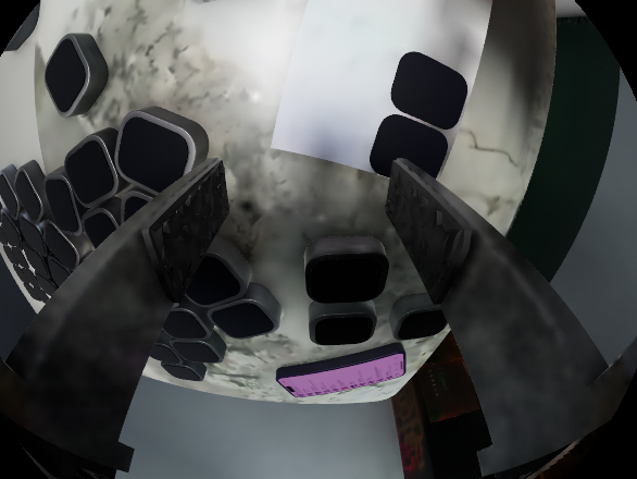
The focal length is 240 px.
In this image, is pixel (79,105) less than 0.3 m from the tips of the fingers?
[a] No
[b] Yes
b
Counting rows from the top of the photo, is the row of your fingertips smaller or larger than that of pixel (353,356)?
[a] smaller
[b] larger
a
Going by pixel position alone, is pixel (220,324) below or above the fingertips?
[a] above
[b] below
b
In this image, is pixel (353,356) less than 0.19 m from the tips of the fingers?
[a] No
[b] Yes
a
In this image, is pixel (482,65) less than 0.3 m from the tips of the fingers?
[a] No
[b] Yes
b
